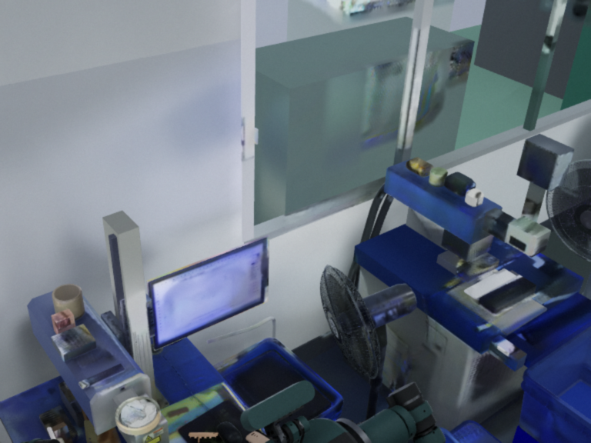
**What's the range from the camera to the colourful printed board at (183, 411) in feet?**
7.3 ft

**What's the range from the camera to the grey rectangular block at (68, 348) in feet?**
6.2 ft

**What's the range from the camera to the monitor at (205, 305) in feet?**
7.2 ft

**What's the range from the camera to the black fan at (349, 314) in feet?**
7.6 ft

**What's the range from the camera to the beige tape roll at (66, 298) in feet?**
6.8 ft

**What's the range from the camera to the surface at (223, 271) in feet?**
7.2 ft

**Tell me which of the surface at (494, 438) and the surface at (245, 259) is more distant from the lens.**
the surface at (494, 438)

